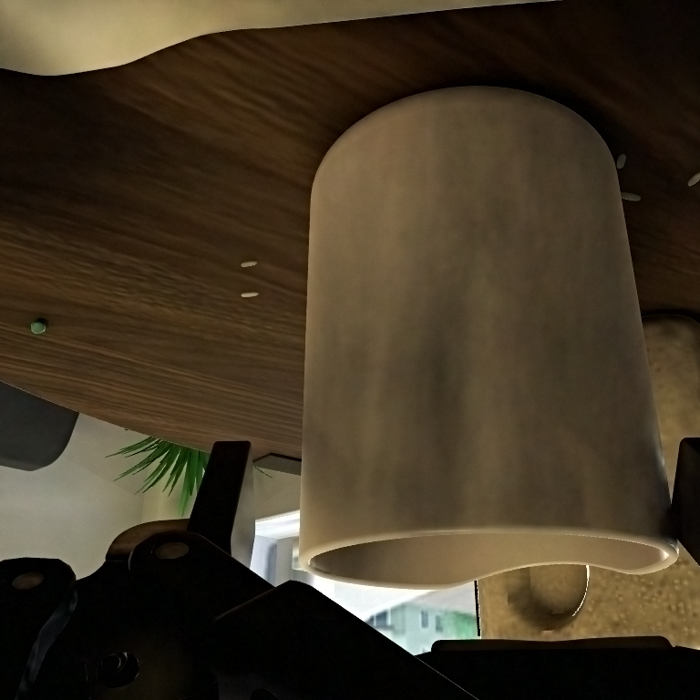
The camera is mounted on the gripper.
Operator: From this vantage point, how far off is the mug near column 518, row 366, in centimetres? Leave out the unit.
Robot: 14.4
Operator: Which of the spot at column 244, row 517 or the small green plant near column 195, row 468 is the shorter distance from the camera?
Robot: spot at column 244, row 517
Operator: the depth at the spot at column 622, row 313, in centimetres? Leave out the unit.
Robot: 16.1
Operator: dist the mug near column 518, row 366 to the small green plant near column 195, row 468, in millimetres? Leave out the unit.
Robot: 1329
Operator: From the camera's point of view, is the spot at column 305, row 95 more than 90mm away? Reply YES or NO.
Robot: YES
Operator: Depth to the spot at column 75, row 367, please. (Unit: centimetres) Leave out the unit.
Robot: 33.5
